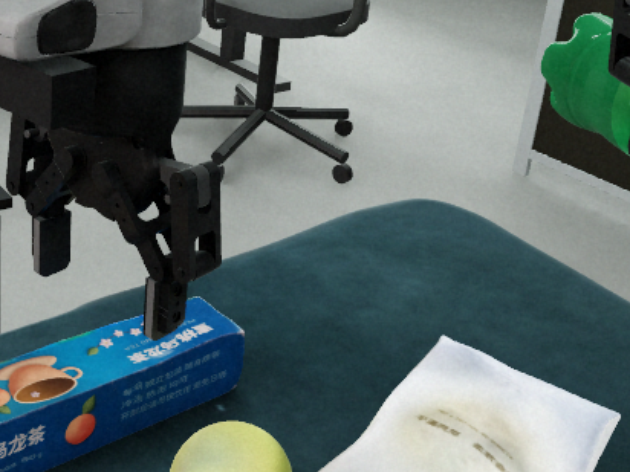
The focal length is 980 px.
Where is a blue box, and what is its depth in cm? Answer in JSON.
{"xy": [118, 382], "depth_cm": 57.4}
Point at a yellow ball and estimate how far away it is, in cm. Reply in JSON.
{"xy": [240, 466], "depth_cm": 50.0}
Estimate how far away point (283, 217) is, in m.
2.548
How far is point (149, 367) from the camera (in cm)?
58.8
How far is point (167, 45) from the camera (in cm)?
47.5
